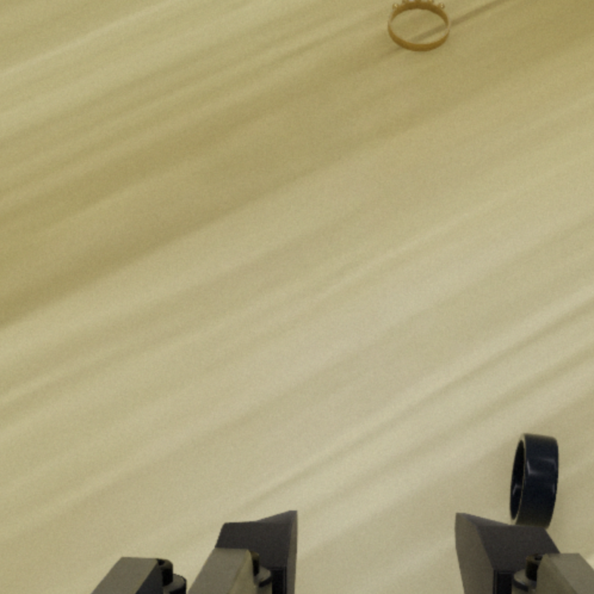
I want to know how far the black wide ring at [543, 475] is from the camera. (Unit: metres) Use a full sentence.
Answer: In this image, the depth of the black wide ring at [543, 475] is roughly 0.257 m.
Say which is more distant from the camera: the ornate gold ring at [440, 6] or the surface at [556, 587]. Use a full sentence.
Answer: Comparing how far the ornate gold ring at [440, 6] and the surface at [556, 587] are from the camera, the farther is the ornate gold ring at [440, 6].
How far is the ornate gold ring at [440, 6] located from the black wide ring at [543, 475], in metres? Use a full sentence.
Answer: The distance from the ornate gold ring at [440, 6] to the black wide ring at [543, 475] is 0.176 m.
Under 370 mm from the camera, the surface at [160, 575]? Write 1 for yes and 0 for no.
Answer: 1
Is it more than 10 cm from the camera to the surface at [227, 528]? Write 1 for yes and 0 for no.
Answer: 1
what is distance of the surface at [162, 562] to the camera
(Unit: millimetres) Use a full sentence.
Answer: Looking through the camera, the surface at [162, 562] is about 163 mm away.
